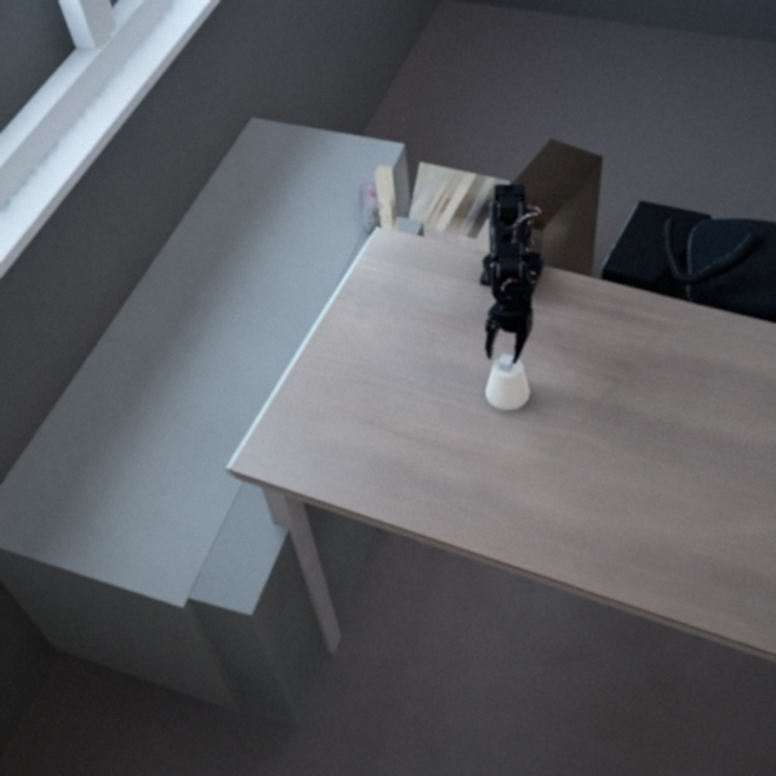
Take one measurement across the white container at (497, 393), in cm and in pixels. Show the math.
Physical size ≈ 6.7 cm
Edges: (488, 382), (528, 387)
Size in the image = √((528 − 488)² + (387 − 382)²) = 40 px
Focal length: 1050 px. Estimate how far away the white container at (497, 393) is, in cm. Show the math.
Depth = focal length × physical size / size in the image = 1050 × 6.7 / 40 = 175.9 cm
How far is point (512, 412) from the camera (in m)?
1.743
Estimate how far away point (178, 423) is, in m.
2.043
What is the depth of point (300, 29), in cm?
276.9
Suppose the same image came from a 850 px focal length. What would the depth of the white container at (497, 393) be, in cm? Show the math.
Depth = focal length × physical size / size in the image = 850 × 6.7 / 40 = 142.4 cm
